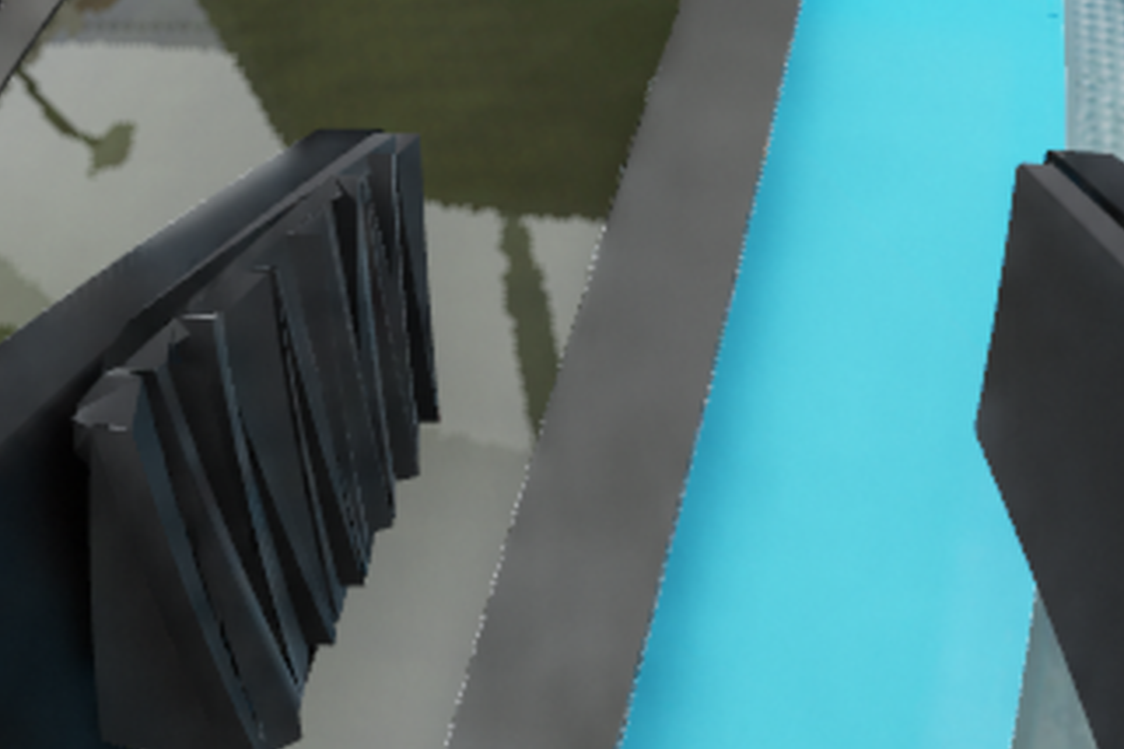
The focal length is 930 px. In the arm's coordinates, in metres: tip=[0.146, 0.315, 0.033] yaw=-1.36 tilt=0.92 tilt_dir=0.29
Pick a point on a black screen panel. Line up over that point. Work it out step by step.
Black screen panel: pixel (544, 593)
Spot straight below the gripper: (749, 501)
Offset right in the picture ~ -0.027 m
Offset up in the picture ~ -0.017 m
Picture right, in the arm's axes = (cos(yaw), sin(yaw)) = (cos(-1.36), sin(-1.36)) = (0.209, -0.978)
Picture up, in the arm's axes = (-sin(yaw), cos(yaw)) = (0.978, 0.209)
Move = offset right * picture right + offset up * picture up = -0.027 * (0.209, -0.978) + (-0.017) * (0.978, 0.209) = (-0.022, 0.023) m
Target = tip + move = (0.146, 0.315) + (-0.022, 0.023) = (0.124, 0.338) m
Length of the move = sqrt((-0.022)**2 + 0.023**2) = 0.032 m
Lined up already (within 0.02 m)? 0.032 >= 0.02, so no
